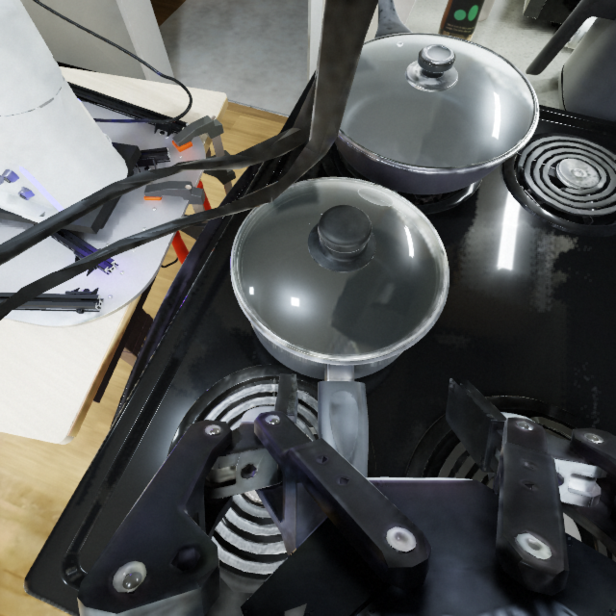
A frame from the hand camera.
<question>what depth is the pan at [439, 185] at
Report lengths in meters. Tell me briefly.</question>
<answer>0.404 metres from the camera.</answer>
<question>How much further from the camera does the spot at [471, 5] appear to be than the spot at [54, 542] in meters? Tell me briefly.</question>
<answer>Roughly 0.374 metres.</answer>
<question>how much further back is the pot at [346, 403] compared to the spot at [355, 601]
Report lengths in meters. Tell me briefly.</question>
<answer>0.199 metres.</answer>
<question>Is the glass lid at [329, 243] at less than 0.1 metres from the camera? Reply YES or NO.</question>
<answer>NO</answer>
<question>How far away does the spot at [146, 92] sit from the point where this was shot in meters? Tell me briefly.</question>
<answer>It's roughly 0.697 metres from the lens.</answer>
<question>Determine the distance from the pot at [346, 403] to the glass lid at [329, 243]. Report lengths in meters. Tell me briefly.</question>
<answer>It comes to 0.121 metres.</answer>
